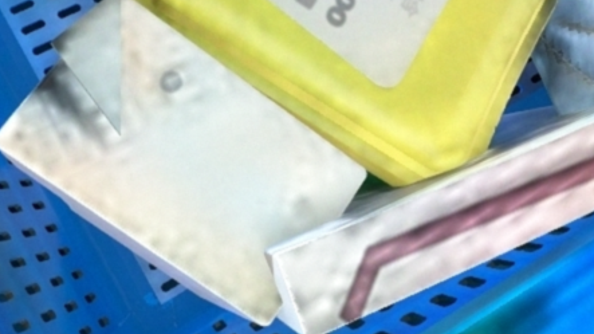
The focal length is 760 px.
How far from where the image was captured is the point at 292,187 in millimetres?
156

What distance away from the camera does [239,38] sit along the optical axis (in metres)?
0.162

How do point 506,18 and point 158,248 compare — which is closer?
point 158,248

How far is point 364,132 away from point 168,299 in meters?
0.094

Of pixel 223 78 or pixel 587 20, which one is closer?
pixel 223 78

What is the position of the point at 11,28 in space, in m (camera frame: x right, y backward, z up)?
(-0.088, -0.235, 0.042)

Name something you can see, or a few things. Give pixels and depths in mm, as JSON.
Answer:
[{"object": "small white box", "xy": [141, 126], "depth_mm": 152}]

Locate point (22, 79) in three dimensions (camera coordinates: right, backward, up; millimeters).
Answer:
(-83, -232, 26)

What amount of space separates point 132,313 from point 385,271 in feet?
0.344

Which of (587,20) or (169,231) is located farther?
(587,20)

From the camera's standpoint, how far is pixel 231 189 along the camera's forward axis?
15.3 cm

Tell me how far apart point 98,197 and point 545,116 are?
11.5 centimetres

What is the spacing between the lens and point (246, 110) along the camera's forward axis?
0.517 feet

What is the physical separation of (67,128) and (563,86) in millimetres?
117

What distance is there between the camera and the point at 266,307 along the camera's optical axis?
0.492 feet

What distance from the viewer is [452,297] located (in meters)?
0.157

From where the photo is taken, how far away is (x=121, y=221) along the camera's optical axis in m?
0.148

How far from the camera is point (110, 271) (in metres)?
0.226
